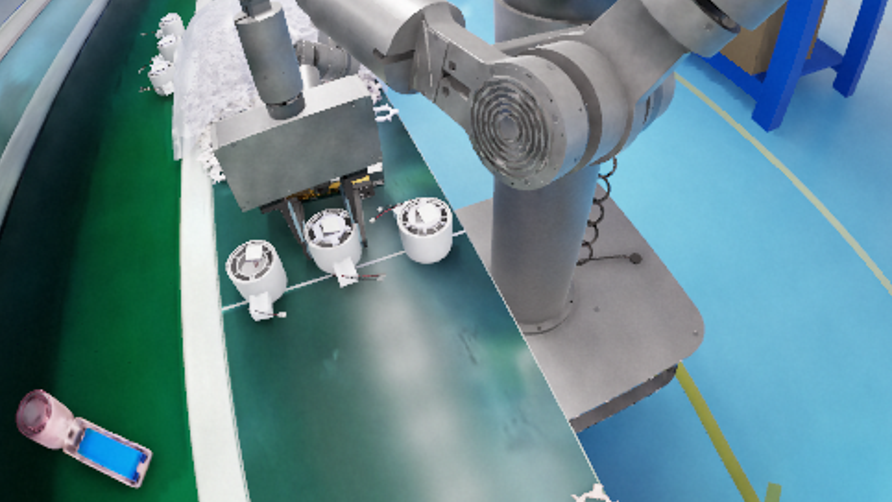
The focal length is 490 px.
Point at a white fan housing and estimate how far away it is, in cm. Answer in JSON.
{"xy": [344, 261], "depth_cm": 55.5}
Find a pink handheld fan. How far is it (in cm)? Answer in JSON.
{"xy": [34, 412], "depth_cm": 43.1}
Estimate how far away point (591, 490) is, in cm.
36.3
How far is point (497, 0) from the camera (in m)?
0.493
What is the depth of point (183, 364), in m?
0.523
